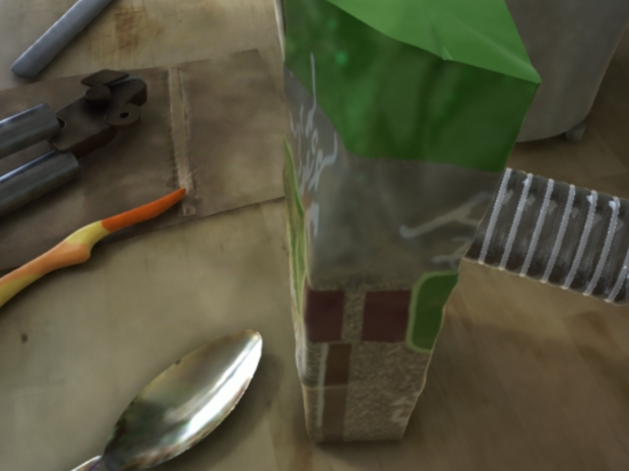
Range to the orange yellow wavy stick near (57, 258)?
That's 41.2 centimeters.
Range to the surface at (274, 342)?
That's 38.8 centimeters.
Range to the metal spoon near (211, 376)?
That's 36.8 centimeters.
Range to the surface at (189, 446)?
That's 33.6 centimeters.
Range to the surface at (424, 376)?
That's 30.4 centimeters.
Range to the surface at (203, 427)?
That's 34.7 centimeters.
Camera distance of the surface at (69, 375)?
The depth is 37.3 centimeters.
